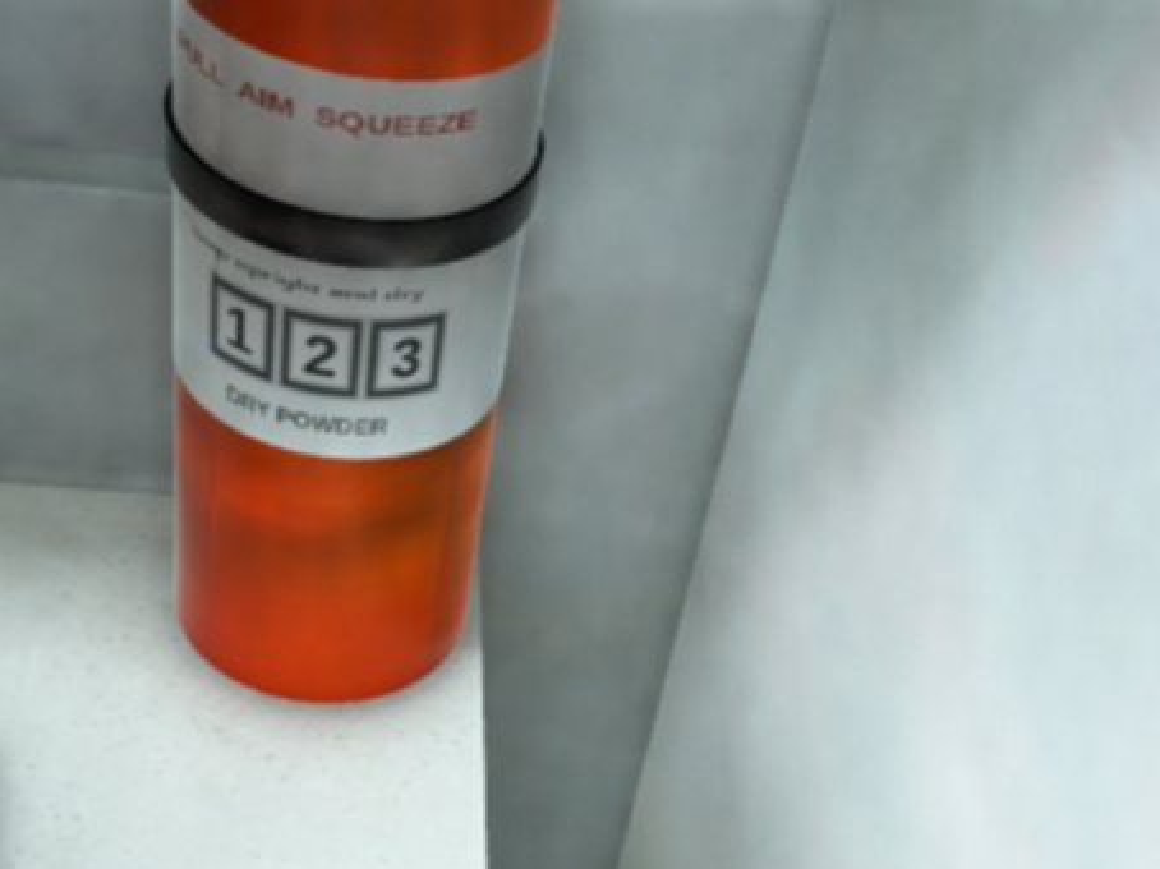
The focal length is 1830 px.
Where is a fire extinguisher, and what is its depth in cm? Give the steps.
Position in the image: (361, 497)
Edges: (173, 351), (505, 351)
Size in pixels = 505 − 173 = 332 px
Physical size ≈ 8.1 cm
Distance = focal length × physical size / size in pixels = 1830 × 8.1 / 332 = 44.6 cm
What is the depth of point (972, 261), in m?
0.352
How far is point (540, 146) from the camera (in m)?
0.439
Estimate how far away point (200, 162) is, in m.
0.405
